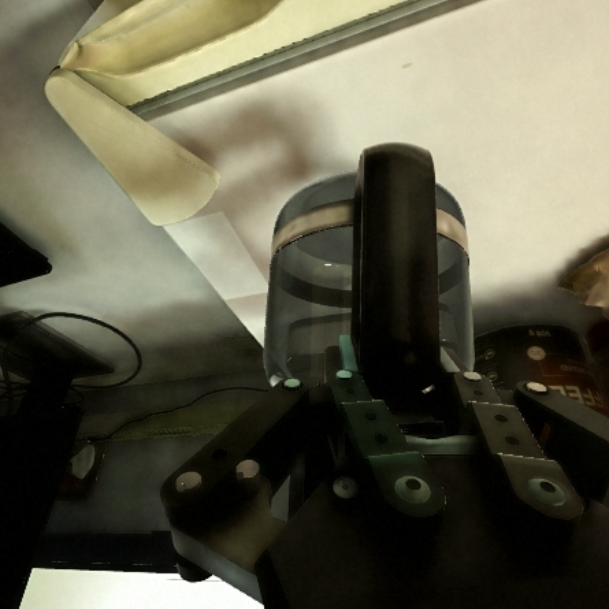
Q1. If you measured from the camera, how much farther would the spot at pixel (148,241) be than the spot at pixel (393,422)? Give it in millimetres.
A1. Compared with the spot at pixel (393,422), the spot at pixel (148,241) is farther from the lens by 434 millimeters.

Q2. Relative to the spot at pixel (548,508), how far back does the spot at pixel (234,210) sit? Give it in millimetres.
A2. The spot at pixel (234,210) is farther from the camera than the spot at pixel (548,508) by 248 millimeters.

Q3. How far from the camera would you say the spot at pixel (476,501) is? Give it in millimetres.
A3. Along the camera's viewing axis, the spot at pixel (476,501) is 69 millimeters out.

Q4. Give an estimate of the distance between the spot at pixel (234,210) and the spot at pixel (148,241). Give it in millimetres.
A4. The straight-line distance between the spot at pixel (234,210) and the spot at pixel (148,241) is 269 millimeters.

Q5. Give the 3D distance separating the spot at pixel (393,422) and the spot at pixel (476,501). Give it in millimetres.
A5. As the crow flies, the spot at pixel (393,422) to the spot at pixel (476,501) is 25 millimeters.

